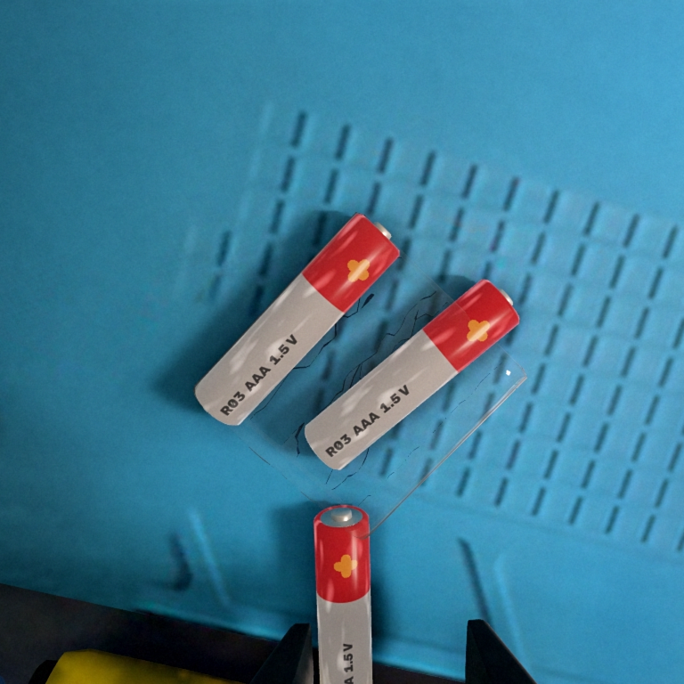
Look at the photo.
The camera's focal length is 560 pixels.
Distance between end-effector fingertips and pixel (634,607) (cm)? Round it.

5

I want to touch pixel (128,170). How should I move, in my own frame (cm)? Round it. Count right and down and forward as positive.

-5, -8, 3

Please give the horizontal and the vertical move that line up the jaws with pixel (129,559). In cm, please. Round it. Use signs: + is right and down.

-5, -1

